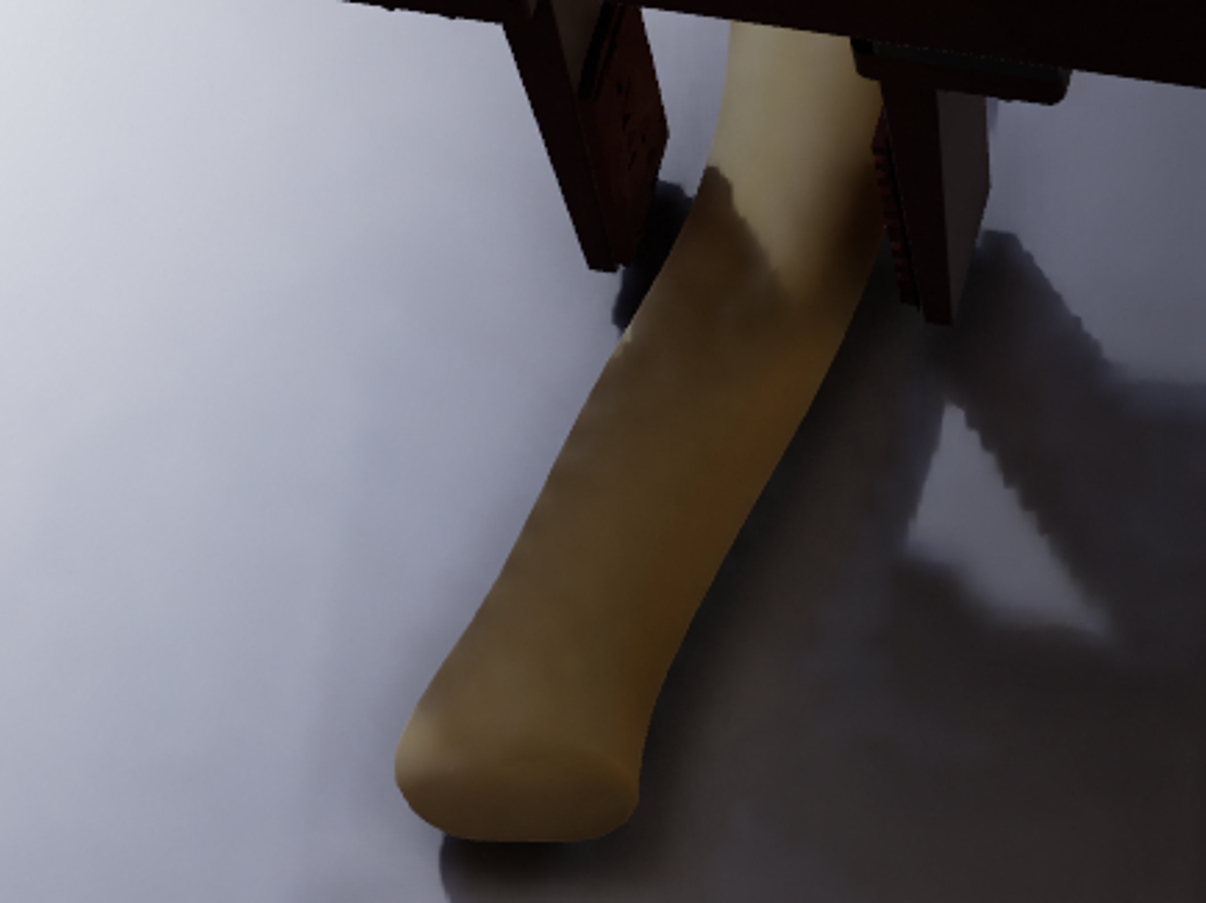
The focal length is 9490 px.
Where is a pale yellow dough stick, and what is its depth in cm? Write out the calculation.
Position in the image: (668, 487)
Opposite edges: (583, 406), (762, 488)
Apparent size = sqrt((762 - 583)^2 + (488 - 406)^2) = 197 px
Physical size ≈ 2.6 cm
Depth = focal length * physical size / apparent size = 9490 * 2.6 / 197 = 125.2 cm
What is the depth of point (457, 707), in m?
1.215
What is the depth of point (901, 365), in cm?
125.3
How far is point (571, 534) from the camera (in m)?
1.221
